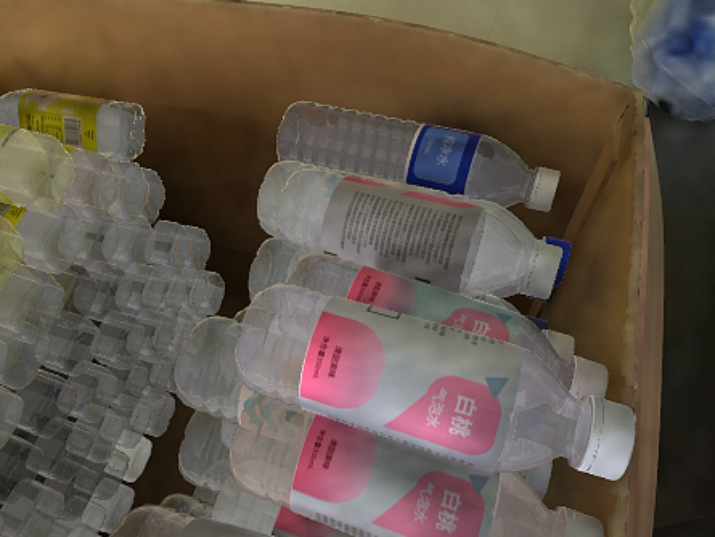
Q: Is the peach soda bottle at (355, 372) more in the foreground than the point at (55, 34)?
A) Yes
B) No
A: A)
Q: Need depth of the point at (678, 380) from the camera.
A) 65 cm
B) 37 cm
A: A)
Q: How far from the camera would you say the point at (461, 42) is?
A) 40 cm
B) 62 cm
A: A)
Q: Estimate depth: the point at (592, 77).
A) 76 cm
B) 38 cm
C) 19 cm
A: B)
